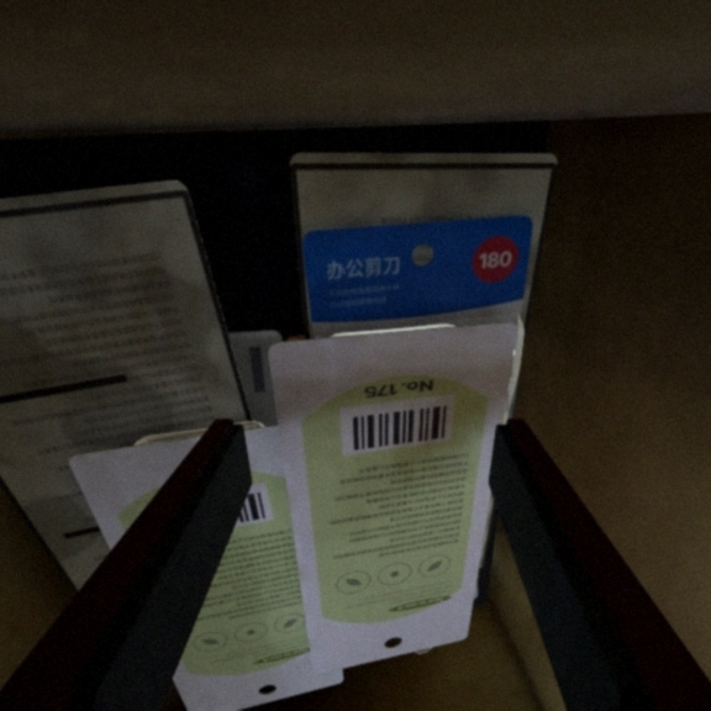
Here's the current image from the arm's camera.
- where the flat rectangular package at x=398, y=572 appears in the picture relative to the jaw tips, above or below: below
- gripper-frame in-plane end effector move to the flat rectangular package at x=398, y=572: 1.1 cm to the right, 9.7 cm down
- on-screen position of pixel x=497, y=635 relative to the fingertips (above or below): below
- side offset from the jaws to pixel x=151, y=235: 6.7 cm to the left
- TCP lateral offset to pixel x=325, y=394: 1.5 cm to the left
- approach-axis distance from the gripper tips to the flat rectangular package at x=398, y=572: 3.4 cm
